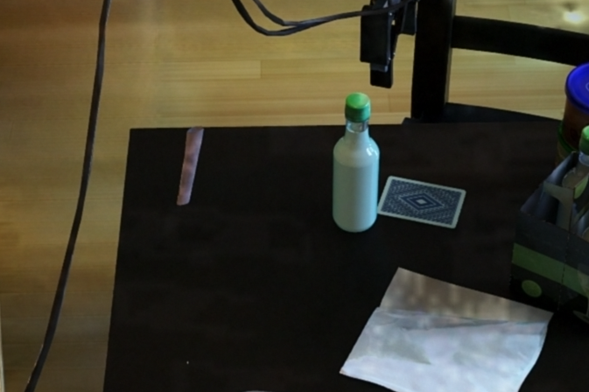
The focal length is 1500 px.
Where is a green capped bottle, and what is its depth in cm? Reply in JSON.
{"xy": [362, 214], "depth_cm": 158.4}
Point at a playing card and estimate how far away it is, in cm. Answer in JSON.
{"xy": [440, 203], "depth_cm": 163.6}
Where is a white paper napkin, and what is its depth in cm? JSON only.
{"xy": [466, 366], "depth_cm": 145.9}
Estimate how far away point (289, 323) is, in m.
1.506
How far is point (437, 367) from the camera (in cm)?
145.8
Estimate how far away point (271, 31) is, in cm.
130.9
